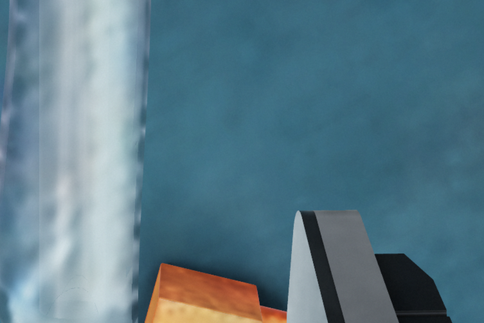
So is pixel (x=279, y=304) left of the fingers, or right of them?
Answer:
right
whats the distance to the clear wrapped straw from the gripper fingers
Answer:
1.8 inches
